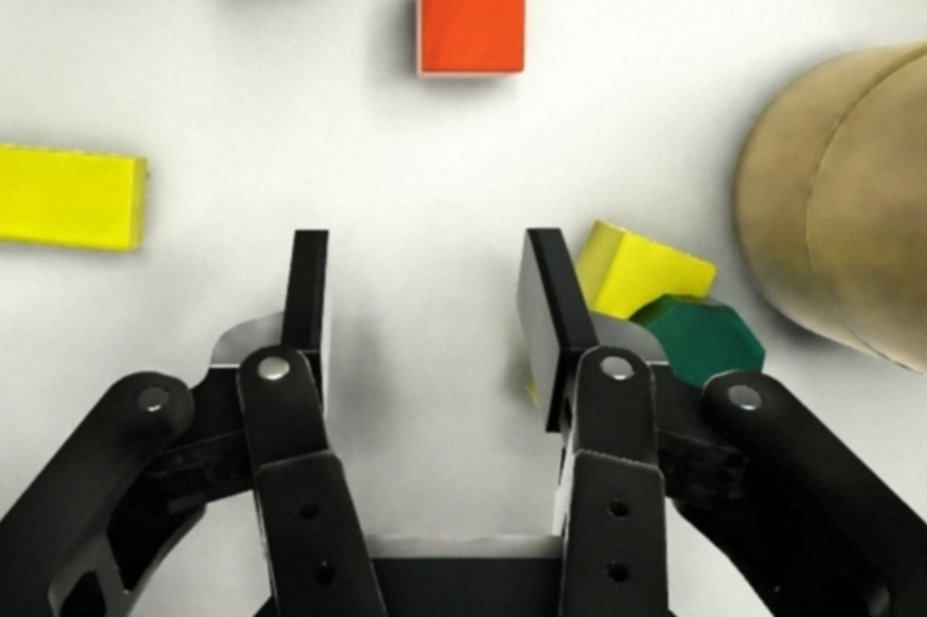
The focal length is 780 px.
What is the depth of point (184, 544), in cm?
27.1
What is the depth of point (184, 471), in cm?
12.7
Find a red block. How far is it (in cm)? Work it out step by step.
Location: (481, 29)
Edges: (417, 22), (525, 22)
Size in pixels = 525 - 417 = 108 px
Actual size ≈ 3.0 cm
Distance = focal length × actual size / size in pixels = 780 × 3.0 / 108 = 21.7 cm
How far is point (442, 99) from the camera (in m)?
0.253
